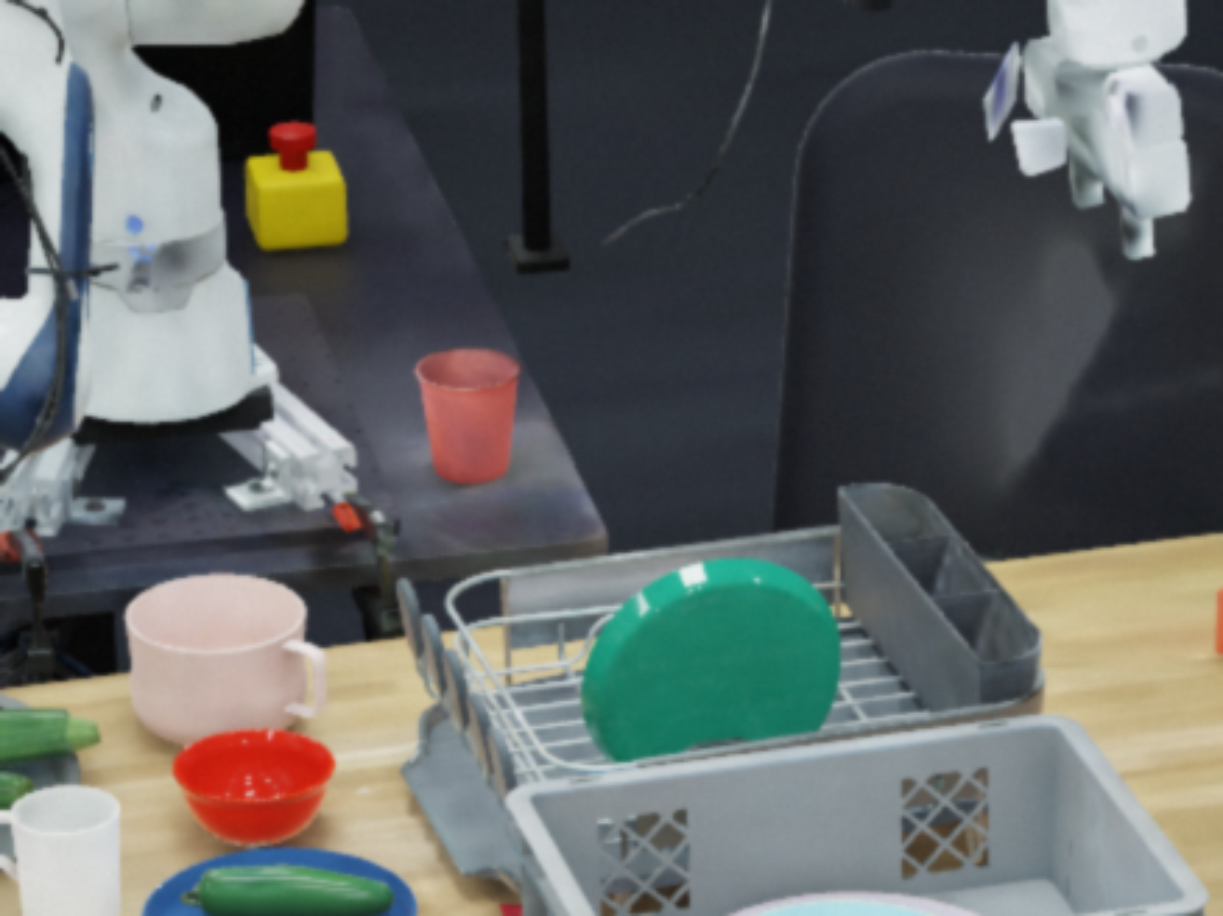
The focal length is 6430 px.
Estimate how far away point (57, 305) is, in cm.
428.4
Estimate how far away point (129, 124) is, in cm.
469.8
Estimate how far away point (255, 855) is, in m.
4.357
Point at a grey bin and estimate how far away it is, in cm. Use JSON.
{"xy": [786, 819], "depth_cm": 428.4}
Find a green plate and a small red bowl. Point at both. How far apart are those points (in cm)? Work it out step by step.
Green plate: at (710, 649), depth ≈ 432.5 cm
Small red bowl: at (244, 777), depth ≈ 445.7 cm
Difference in the image plane ≈ 33.9 cm
Depth difference = 445.7 − 432.5 = 13.2 cm
Distance = √(difference in the image plane² + depth difference²) = √(33.9² + 13.2²) = 36.4 cm
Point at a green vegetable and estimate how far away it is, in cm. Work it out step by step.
Pixel: (258, 886)
Edges: (182, 893), (393, 893)
Size in pixels = 393 − 182 = 211 px
True size ≈ 14.1 cm
Depth = focal length × true size / size in pixels = 6430 × 14.1 / 211 = 429.7 cm
